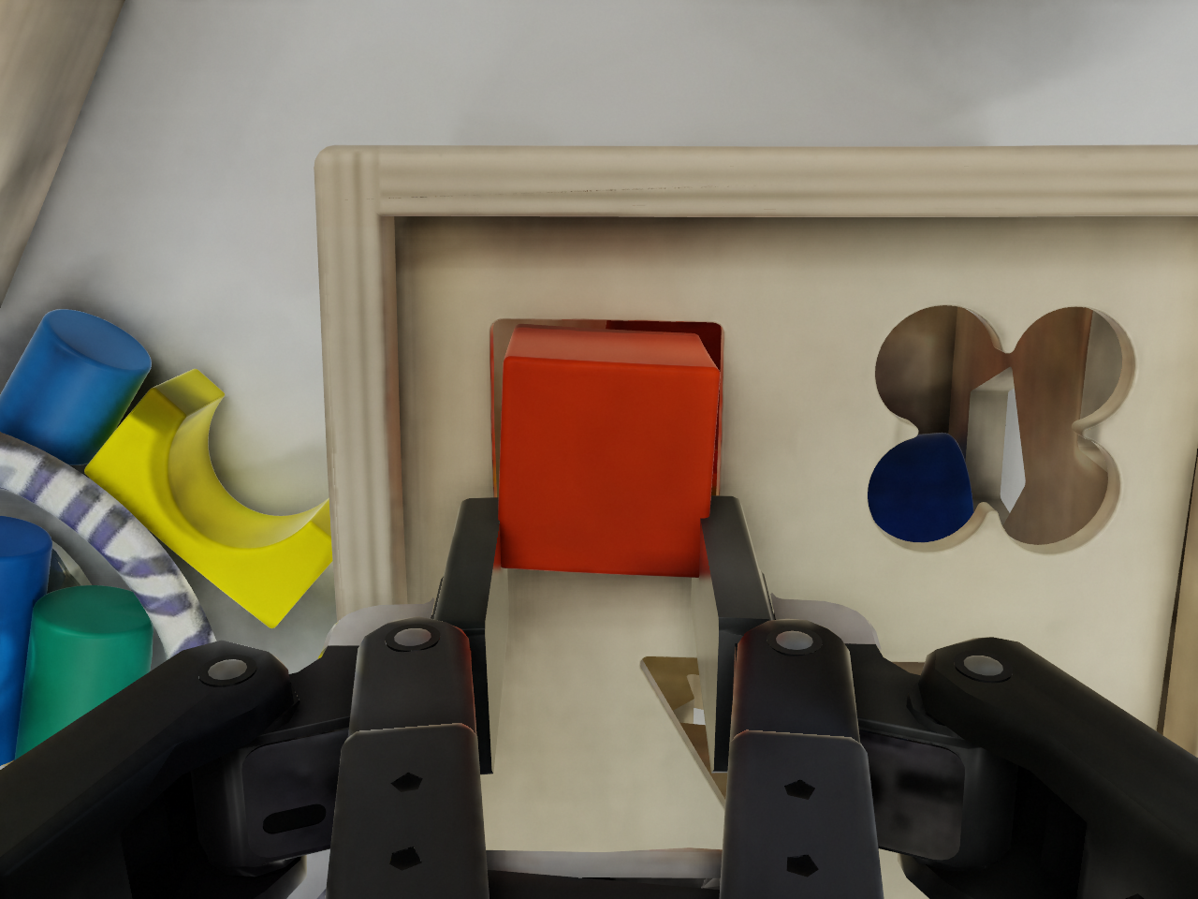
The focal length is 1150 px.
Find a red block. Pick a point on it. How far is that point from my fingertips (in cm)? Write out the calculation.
Where the fingertips would meet: pixel (601, 560), depth ≈ 17.1 cm
Red block: pixel (618, 478), depth ≈ 15.5 cm
Forward = object depth − fingertip depth = 15.5 − 17.1 = -1.6 cm
Right of the fingertips ≈ 0.2 cm
Down from the fingertips ≈ -1.3 cm
Distance = √(forward² + right² + down²) = √((-1.6)² + 0.2² + (-1.3)²) = 2.1 cm
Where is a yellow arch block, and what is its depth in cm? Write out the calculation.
Pixel: (264, 553)
Opposite edges: (130, 412), (318, 577)
Apparent size = √((318 − 130)² + (577 − 412)²) = 250 px
Actual size ≈ 6.0 cm
Depth = focal length × actual size ÷ apparent size = 1150 × 6.0 ÷ 250 = 27.6 cm
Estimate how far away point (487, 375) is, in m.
0.174
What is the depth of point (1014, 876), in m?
0.121
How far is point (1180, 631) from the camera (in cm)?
18.1
